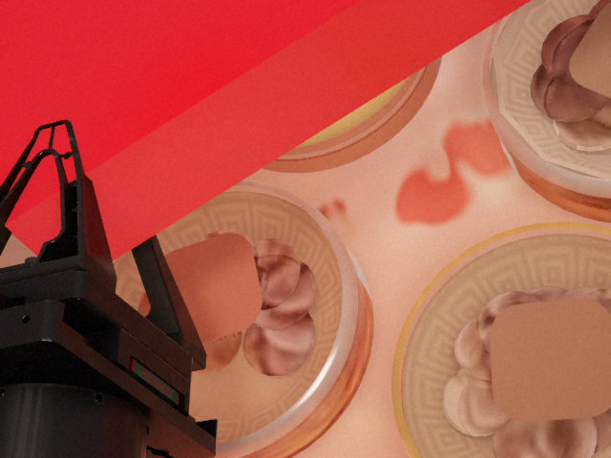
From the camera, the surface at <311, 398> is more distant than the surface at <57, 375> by 8.1 centimetres.
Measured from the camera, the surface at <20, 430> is 34.7 centimetres away.
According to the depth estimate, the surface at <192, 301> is 46.0 centimetres from the camera.
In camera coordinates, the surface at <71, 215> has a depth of 37.9 centimetres.
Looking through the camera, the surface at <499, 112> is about 45.4 centimetres away.
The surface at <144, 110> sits 39.7 centimetres from the camera.
